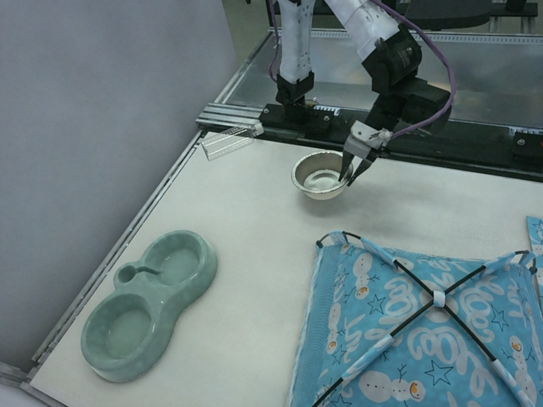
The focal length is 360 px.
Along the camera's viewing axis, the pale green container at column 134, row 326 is 68.9 cm out.
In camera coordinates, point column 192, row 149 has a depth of 102.7 cm.
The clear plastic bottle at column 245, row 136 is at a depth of 92.4 cm.
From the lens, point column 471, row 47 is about 105.7 cm away.
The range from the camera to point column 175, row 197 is 89.3 cm.
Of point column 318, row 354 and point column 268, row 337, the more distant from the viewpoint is point column 268, row 337.
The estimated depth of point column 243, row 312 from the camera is 67.6 cm.
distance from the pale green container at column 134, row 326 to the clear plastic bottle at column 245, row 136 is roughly 51.2 cm
